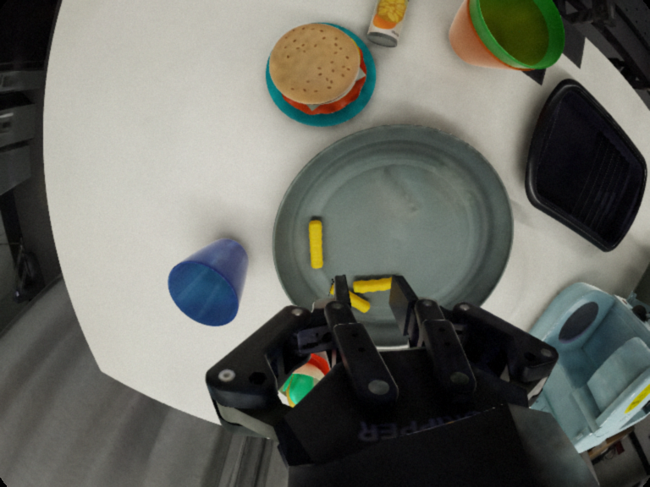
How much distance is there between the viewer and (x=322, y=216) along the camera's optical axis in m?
0.280

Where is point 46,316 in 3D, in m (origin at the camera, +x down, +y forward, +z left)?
(0.374, 0.855, 1.423)

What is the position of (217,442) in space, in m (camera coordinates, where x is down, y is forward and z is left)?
(0.769, 0.815, 0.413)

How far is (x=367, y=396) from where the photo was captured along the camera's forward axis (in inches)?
2.64

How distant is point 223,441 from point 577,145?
130.0 cm

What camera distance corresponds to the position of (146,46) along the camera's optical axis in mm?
207

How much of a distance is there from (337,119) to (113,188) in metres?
0.297

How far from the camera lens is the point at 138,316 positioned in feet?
1.267

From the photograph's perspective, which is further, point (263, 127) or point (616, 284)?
point (616, 284)

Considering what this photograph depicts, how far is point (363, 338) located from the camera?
0.093 m

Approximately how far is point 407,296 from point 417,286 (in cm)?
18.4

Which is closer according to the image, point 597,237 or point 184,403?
point 597,237

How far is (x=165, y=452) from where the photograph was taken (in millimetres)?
677

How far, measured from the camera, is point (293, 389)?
0.347 meters

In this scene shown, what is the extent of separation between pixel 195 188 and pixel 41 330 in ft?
4.746

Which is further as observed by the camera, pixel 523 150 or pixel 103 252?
pixel 103 252

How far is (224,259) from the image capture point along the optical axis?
0.834 feet
